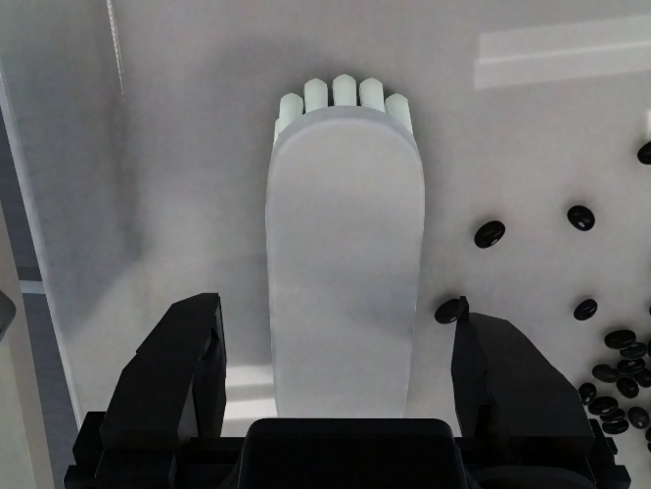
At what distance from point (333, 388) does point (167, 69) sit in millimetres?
90

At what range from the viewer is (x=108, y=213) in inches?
6.64

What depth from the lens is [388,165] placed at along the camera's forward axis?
0.468 feet

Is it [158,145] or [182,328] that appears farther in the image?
[158,145]

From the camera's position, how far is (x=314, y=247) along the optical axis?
154mm

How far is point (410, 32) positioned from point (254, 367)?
0.111 meters

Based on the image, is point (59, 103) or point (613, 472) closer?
point (613, 472)

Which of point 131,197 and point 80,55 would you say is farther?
point 131,197

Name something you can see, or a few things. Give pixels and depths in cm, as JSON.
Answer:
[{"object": "white brush", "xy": [351, 292], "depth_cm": 16.1}, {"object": "black bean", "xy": [649, 153], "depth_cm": 16.6}]

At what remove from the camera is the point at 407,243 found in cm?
15.3

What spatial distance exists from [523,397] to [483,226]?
6.7 centimetres

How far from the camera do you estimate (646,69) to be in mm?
159

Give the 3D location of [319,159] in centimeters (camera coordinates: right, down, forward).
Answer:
(-0.1, -1.8, 14.2)

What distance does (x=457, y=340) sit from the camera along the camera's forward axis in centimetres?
14.9

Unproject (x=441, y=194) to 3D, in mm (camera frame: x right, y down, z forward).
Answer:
(30, -13, 177)

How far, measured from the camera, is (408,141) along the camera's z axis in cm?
14.0

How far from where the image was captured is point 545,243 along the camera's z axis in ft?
0.609

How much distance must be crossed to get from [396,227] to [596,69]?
0.061m
